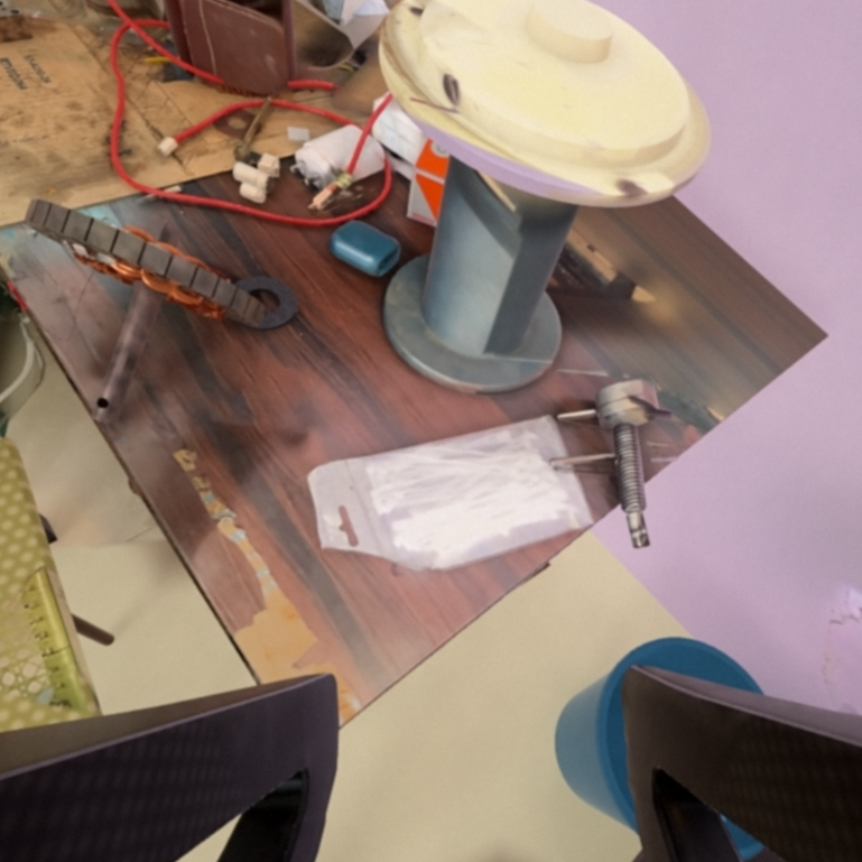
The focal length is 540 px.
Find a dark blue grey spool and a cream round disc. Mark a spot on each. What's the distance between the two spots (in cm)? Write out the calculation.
Dark blue grey spool: pixel (466, 340), depth ≈ 40.7 cm
Cream round disc: pixel (540, 107), depth ≈ 23.5 cm
Gap in the image plane ≈ 6.7 cm
Depth gap = 40.7 − 23.5 = 17.2 cm
Straight-line distance = √(gap in the image plane² + depth gap²) = √(6.7² + 17.2²) = 18.5 cm
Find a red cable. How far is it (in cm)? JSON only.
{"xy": [117, 37], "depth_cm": 49.1}
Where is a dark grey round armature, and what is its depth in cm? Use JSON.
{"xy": [194, 284], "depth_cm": 29.3}
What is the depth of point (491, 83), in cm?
23.5
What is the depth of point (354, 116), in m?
0.536
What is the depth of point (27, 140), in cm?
42.9
